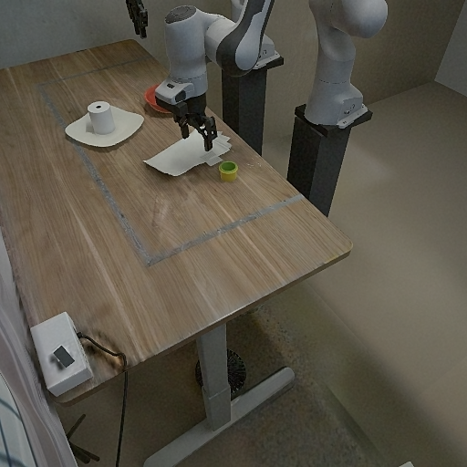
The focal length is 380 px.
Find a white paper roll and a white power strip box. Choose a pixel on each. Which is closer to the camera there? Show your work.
White paper roll: at (95, 109), depth ≈ 120.6 cm
White power strip box: at (66, 355), depth ≈ 70.7 cm
Depths: 70.7 < 120.6
Closer to the camera: white power strip box
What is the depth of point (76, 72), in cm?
155.7
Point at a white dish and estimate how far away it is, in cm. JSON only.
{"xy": [127, 128], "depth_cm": 128.1}
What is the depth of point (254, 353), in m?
1.667
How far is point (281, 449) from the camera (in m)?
1.419
